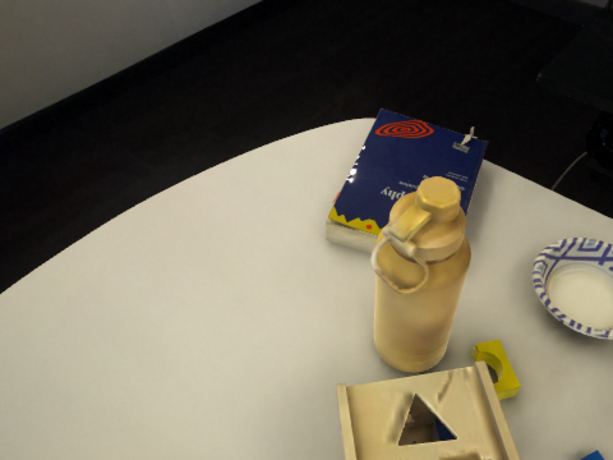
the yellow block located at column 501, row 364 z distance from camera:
54.4 cm
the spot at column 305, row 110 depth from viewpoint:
214.9 cm
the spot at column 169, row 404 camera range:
58.8 cm
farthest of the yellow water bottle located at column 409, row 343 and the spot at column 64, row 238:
the spot at column 64, row 238
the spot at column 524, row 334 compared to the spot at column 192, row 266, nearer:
the spot at column 524, row 334
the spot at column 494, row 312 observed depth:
61.6 cm
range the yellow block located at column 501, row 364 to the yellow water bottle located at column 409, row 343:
12.0 cm
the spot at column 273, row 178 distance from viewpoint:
81.5 cm
